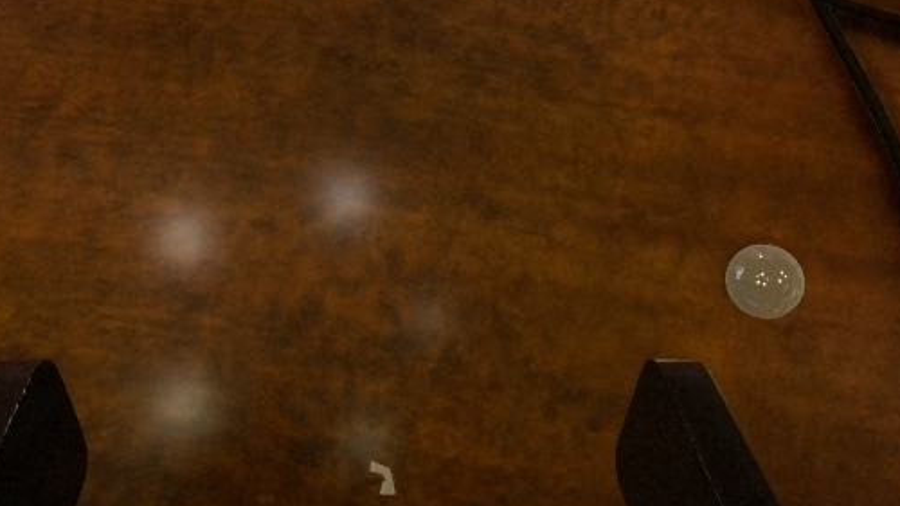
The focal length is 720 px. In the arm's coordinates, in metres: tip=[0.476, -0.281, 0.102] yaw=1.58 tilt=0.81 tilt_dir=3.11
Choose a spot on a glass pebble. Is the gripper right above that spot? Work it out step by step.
Glass pebble: pixel (780, 289)
Where the gripper would land: (342, 365)
Offset right in the picture ≈ 0.121 m
Offset up in the picture ≈ 0.021 m
Picture right, in the arm's axes = (cos(yaw), sin(yaw)) = (cos(1.58), sin(1.58)) = (-0.009, 1.000)
Picture up, in the arm's axes = (-sin(yaw), cos(yaw)) = (-1.000, -0.009)
Move = offset right × picture right + offset up × picture up = 0.121 × (-0.009, 1.000) + 0.021 × (-1.000, -0.009) = (-0.022, 0.121) m
Goal = tip + move = (0.476, -0.281) + (-0.022, 0.121) = (0.454, -0.160) m
Length of the move = √((-0.022)² + 0.121²) = 0.123 m
Lined up (within 0.02 m)? 0.123 ≥ 0.02, so no
